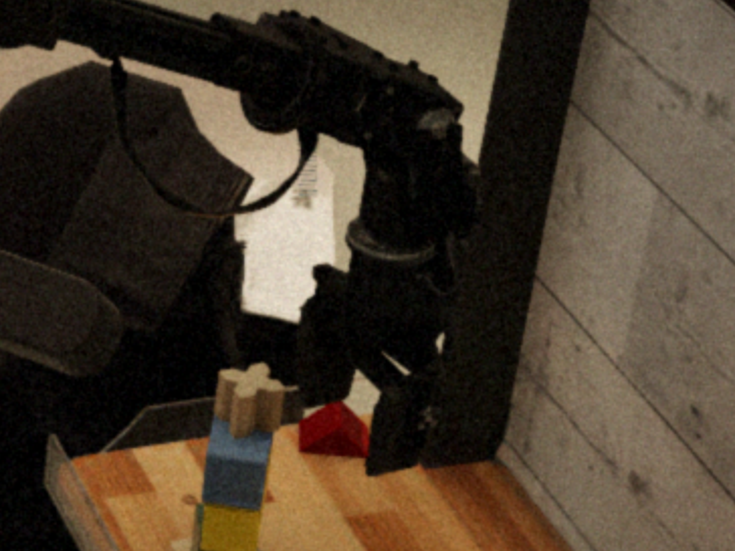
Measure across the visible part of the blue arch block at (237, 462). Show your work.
Real span ≈ 2.9 cm
Edges: (206, 457), (266, 468)
Apparent span = √((266 − 206)² + (468 − 457)²) = 61 px
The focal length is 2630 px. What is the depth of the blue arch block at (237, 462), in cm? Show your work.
Distance = focal length × real span ÷ apparent span = 2630 × 2.9 ÷ 61 = 125.0 cm
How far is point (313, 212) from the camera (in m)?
1.773
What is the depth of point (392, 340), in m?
1.193
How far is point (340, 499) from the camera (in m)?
1.417
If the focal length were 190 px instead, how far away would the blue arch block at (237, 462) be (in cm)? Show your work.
Distance = focal length × real span ÷ apparent span = 190 × 2.9 ÷ 61 = 9.0 cm
